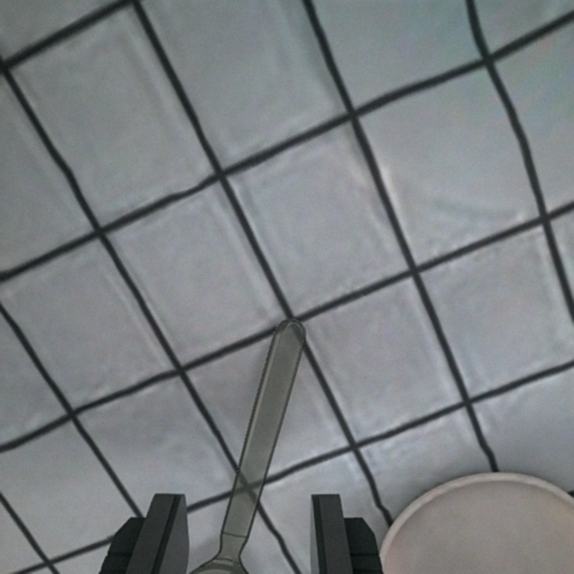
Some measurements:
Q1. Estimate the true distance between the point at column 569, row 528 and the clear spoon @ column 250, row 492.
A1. Approximately 10 centimeters.

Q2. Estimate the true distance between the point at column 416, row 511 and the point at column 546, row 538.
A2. Approximately 4 centimeters.

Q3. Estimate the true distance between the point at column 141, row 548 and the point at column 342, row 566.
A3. Approximately 4 centimeters.

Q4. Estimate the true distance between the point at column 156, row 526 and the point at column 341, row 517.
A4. Approximately 4 centimeters.

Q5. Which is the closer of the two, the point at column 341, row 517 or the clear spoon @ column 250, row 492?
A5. Pretty sure it's the point at column 341, row 517.

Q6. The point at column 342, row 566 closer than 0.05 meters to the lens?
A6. no

